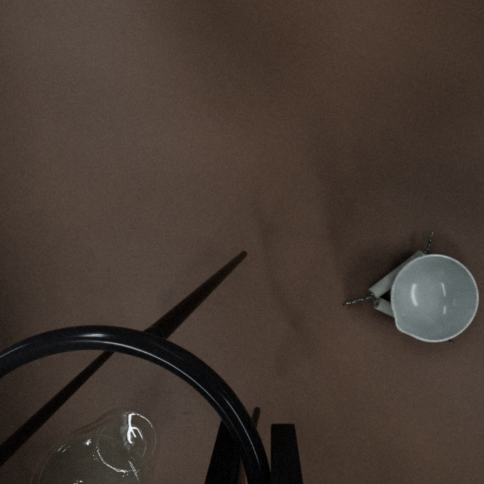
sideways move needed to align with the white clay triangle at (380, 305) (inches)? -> Right by 3.8 inches
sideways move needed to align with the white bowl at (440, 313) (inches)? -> Right by 5.7 inches
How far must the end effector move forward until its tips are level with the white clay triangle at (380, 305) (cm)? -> 13.4 centimetres
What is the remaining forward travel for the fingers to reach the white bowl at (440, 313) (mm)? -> 131 millimetres
